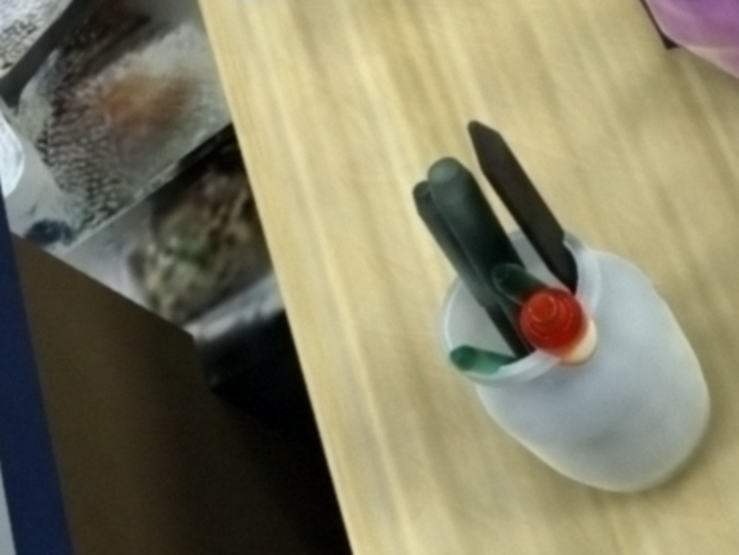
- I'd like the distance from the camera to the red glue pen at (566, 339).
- around 52.1 centimetres
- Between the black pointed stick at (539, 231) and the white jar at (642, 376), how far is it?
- around 6.4 centimetres
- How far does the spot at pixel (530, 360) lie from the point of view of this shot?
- around 53.2 centimetres
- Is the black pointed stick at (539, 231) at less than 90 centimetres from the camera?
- yep
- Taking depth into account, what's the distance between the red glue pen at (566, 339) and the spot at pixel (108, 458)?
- around 66.6 centimetres
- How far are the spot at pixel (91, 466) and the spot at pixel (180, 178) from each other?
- around 38.7 centimetres
